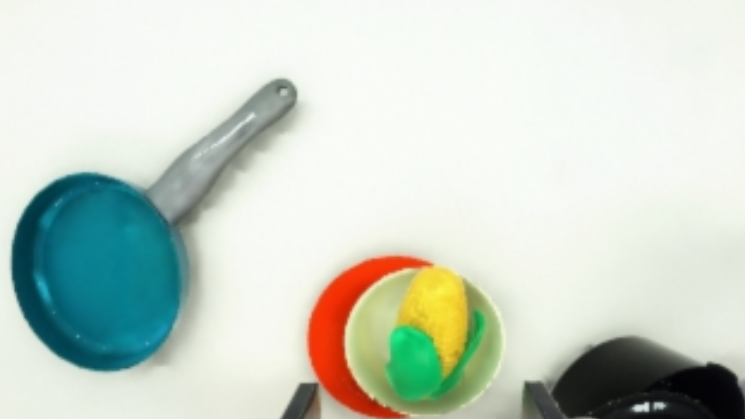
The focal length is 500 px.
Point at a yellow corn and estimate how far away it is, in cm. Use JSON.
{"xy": [444, 341], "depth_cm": 23.0}
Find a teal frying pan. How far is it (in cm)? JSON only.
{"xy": [77, 259], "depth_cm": 25.6}
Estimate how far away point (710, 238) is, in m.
0.31
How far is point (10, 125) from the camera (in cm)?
25.0
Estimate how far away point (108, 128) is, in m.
0.26
